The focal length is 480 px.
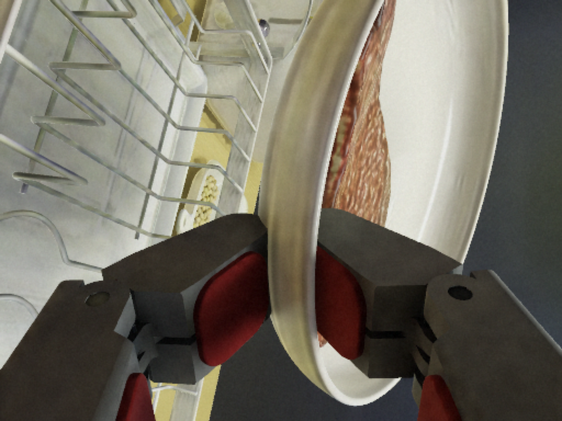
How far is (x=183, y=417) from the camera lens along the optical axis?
0.355 metres

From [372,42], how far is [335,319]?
0.088 meters

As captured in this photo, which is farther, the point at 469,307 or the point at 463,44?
the point at 463,44

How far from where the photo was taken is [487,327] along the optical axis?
0.109 metres

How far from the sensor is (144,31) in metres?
0.353

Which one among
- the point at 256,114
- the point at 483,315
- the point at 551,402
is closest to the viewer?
the point at 551,402

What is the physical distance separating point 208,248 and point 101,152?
0.698 ft

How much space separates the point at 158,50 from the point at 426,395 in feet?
1.124

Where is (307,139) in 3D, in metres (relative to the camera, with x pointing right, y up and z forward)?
(0.008, 0.020, 0.137)

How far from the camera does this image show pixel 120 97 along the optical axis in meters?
0.336

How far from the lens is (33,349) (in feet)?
0.349

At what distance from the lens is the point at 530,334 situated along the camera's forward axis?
0.106 meters

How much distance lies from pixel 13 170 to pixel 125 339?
7.40 inches

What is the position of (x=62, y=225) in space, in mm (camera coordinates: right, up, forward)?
(-135, -9, 297)

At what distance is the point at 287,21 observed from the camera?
42.7 centimetres

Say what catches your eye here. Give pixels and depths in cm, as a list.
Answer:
- white dish rack [242,160]: 39.7 cm

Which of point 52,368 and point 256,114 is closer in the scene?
point 52,368

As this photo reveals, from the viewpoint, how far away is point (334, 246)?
143mm
